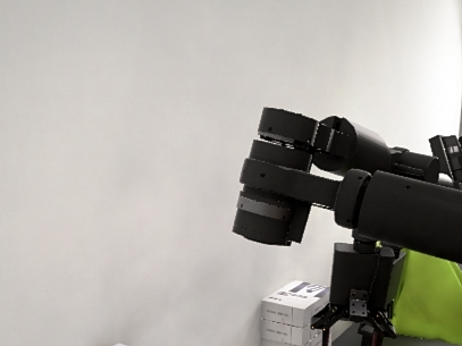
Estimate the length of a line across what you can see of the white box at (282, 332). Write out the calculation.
Actual size ≈ 10.2 cm
Endpoints: (261, 330), (315, 336)
Apparent size = √((315 − 261)² + (336 − 330)²) = 54 px
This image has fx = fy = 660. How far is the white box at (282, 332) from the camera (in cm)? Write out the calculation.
Depth = focal length × actual size ÷ apparent size = 660 × 10.2 ÷ 54 = 124.7 cm
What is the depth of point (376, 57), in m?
1.562
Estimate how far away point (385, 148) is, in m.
0.888
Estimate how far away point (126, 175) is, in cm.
82.6
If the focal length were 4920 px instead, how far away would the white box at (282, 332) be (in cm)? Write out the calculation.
Depth = focal length × actual size ÷ apparent size = 4920 × 10.2 ÷ 54 = 929.3 cm
